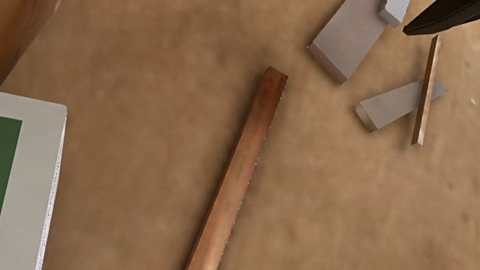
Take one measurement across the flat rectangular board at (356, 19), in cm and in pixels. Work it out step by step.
Physical span ≈ 4.0 cm
Edge pixels: (340, 6), (378, 37)
Span in the image = √((378 - 340)² + (37 - 6)²) = 49 px
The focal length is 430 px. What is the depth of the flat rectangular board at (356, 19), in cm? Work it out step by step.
Depth = focal length × physical span / span in the image = 430 × 4.0 / 49 = 35.1 cm
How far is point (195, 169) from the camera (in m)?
0.270
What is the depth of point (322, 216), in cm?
28.8
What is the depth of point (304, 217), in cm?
28.4
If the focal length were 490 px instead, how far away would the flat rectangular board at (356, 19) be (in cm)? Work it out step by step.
Depth = focal length × physical span / span in the image = 490 × 4.0 / 49 = 40.0 cm
